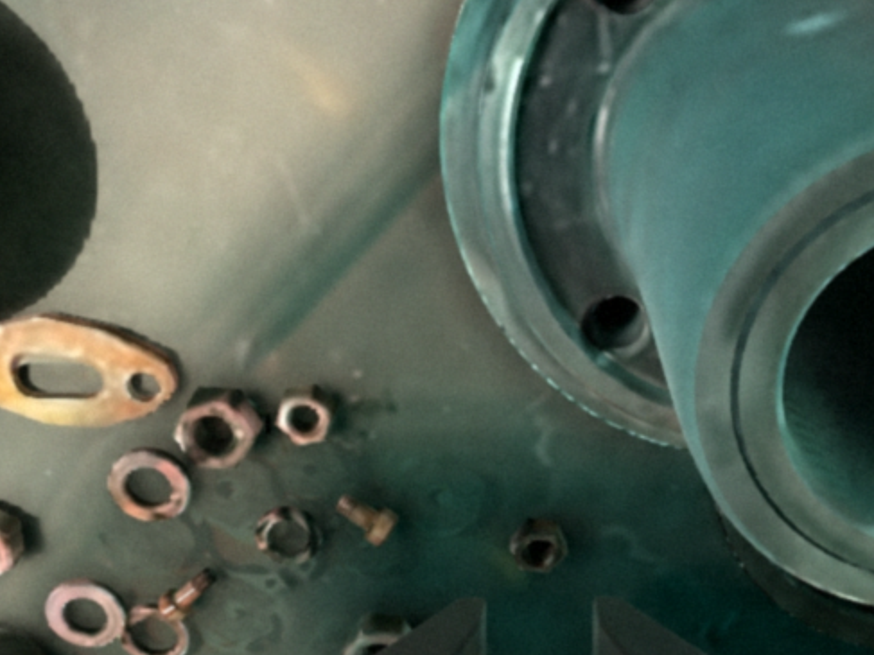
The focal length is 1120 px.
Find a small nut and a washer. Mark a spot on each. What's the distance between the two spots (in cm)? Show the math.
Small nut: at (532, 524), depth ~ 19.3 cm
Washer: at (148, 510), depth ~ 19.3 cm
Difference in the image plane ~ 6.6 cm
Depth difference = 19.3 - 19.3 = 0.0 cm
Distance = sqrt(difference in the image plane**2 + depth difference**2) = sqrt(6.6**2 + 0.0**2) = 6.6 cm
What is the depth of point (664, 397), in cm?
16.2
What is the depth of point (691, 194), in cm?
9.7
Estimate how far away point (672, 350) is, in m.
0.092
